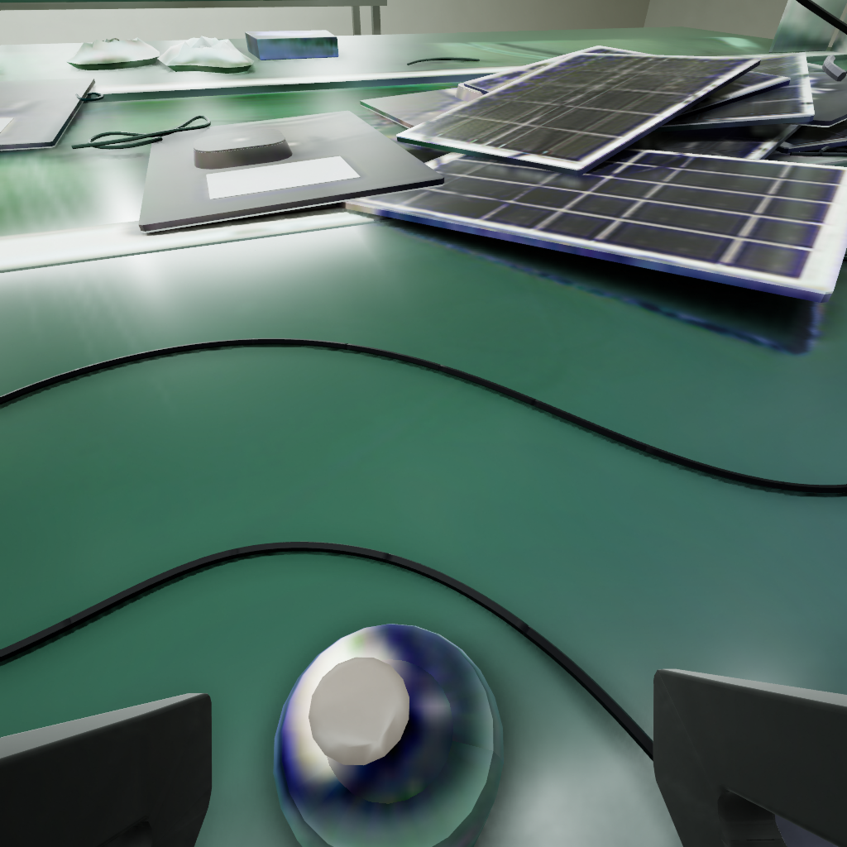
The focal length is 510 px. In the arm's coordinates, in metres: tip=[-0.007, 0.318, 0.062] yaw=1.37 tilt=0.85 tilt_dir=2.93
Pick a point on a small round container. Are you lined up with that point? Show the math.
Small round container: pixel (423, 704)
Where the gripper would land, going straight down: (430, 761)
Gap right in the picture ≈ -0.002 m
Gap up in the picture ≈ 0.008 m
Picture right, in the arm's axes = (cos(yaw), sin(yaw)) = (cos(1.37), sin(1.37)) = (0.199, 0.980)
Picture up, in the arm's axes = (-sin(yaw), cos(yaw)) = (-0.980, 0.199)
Move = gap right × picture right + gap up × picture up = -0.002 × (0.199, 0.980) + 0.008 × (-0.980, 0.199) = (-0.008, 0.000) m
Target = tip + move = (-0.007, 0.318) + (-0.008, 0.000) = (-0.015, 0.318) m
Length of the move = √((-0.008)² + 0.000²) = 0.008 m
Lined up (within 0.02 m)? 0.008 < 0.02, so yes
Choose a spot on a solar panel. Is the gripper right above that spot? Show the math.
Solar panel: pixel (614, 93)
Where the gripper would land, going straight down: (430, 761)
Gap right in the picture ≈ 0.141 m
Gap up in the picture ≈ 0.427 m
Picture right, in the arm's axes = (cos(yaw), sin(yaw)) = (cos(1.37), sin(1.37)) = (0.199, 0.980)
Picture up, in the arm's axes = (-sin(yaw), cos(yaw)) = (-0.980, 0.199)
Move = gap right × picture right + gap up × picture up = 0.141 × (0.199, 0.980) + 0.427 × (-0.980, 0.199) = (-0.390, 0.223) m
Target = tip + move = (-0.007, 0.318) + (-0.390, 0.223) = (-0.397, 0.541) m
Length of the move = √((-0.390)² + 0.223²) = 0.449 m
Lined up (within 0.02 m)? 0.449 ≥ 0.02, so no
